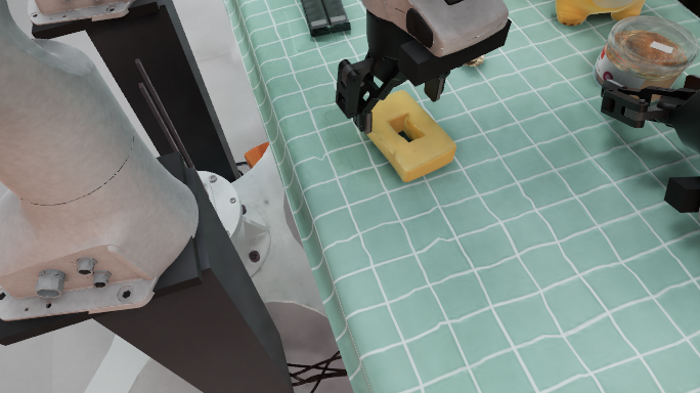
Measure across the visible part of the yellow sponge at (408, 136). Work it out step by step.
Actual size ~ 7.0 cm
Edge pixels: (384, 155), (431, 118)
Size in the image = sqrt((431 - 384)**2 + (155 - 118)**2) = 60 px
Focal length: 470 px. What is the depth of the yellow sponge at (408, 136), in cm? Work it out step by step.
Depth = focal length * actual size / size in the image = 470 * 7.0 / 60 = 54.8 cm
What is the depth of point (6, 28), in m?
0.258
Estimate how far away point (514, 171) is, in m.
0.529
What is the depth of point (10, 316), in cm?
46.2
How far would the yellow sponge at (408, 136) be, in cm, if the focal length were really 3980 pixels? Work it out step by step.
Depth = focal length * actual size / size in the image = 3980 * 7.0 / 60 = 464.3 cm
